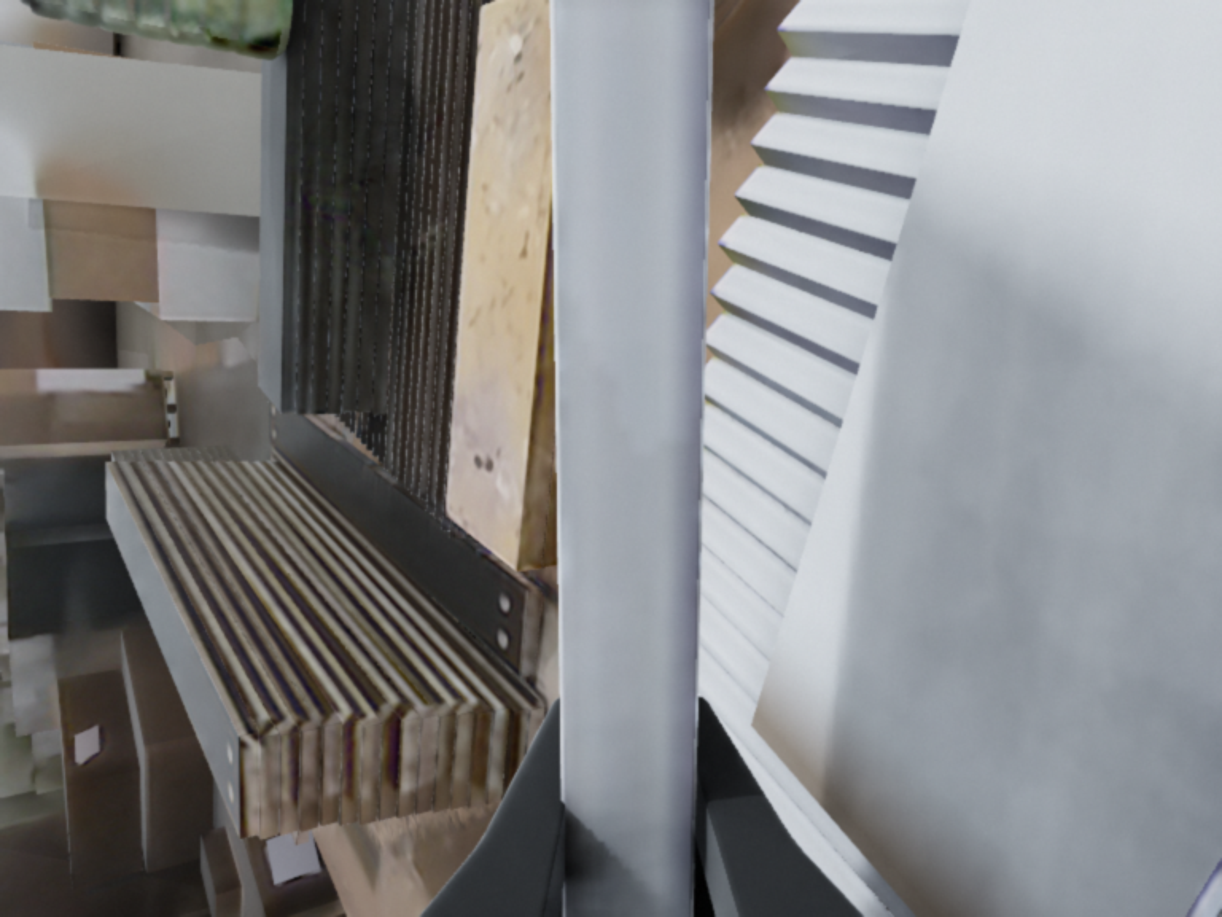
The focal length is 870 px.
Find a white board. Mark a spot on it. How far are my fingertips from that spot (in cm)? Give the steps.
Where the fingertips would meet: at (629, 727), depth ≈ 12.1 cm
White board: at (626, 406), depth ≈ 8.2 cm
Ahead = object depth − fingertip depth = 8.2 − 12.1 = -3.9 cm
Right of the fingertips ≈ -0.1 cm
Down from the fingertips ≈ -4.3 cm
Distance = √(ahead² + right² + down²) = √((-3.9)² + (-0.1)² + (-4.3)²) = 5.8 cm
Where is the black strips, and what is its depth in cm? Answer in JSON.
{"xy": [331, 405], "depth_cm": 69.1}
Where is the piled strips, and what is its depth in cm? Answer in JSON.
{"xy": [291, 696], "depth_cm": 62.1}
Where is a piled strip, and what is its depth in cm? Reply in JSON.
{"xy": [215, 715], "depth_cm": 62.3}
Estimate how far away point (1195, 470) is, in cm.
15.4
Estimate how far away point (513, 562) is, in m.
0.528
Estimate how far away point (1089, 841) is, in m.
0.174
